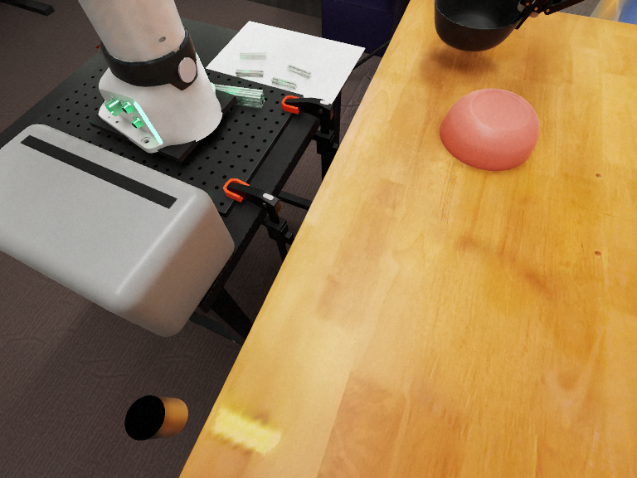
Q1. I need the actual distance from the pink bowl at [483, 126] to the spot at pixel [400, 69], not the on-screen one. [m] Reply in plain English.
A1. Best guess: 0.268 m.

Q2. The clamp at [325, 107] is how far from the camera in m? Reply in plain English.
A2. It's 0.598 m away.

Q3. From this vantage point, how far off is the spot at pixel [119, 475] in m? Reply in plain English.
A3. It's roughly 0.996 m from the lens.

